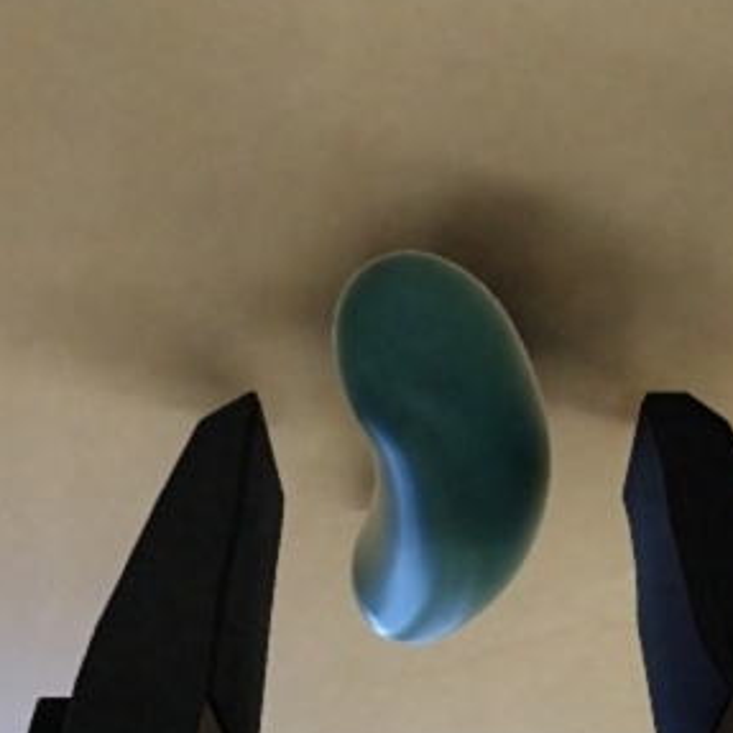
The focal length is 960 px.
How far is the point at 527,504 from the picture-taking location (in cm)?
11.7

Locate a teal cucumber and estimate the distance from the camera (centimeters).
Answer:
(440, 532), 11.6 centimeters

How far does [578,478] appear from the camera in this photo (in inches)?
5.99

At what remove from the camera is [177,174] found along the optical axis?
4.23 inches

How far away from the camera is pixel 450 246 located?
0.373ft

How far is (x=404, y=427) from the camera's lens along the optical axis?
10.3 cm

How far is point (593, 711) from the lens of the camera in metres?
0.23

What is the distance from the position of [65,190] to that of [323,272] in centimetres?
3.1

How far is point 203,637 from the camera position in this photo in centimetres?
9.9

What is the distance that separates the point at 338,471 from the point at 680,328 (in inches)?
2.28

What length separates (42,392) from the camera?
0.462ft

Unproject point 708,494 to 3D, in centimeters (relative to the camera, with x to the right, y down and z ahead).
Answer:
(3.8, 1.4, 10.6)

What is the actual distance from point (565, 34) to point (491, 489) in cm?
5.1

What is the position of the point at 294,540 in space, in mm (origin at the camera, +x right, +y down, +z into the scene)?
(-12, 28, 171)
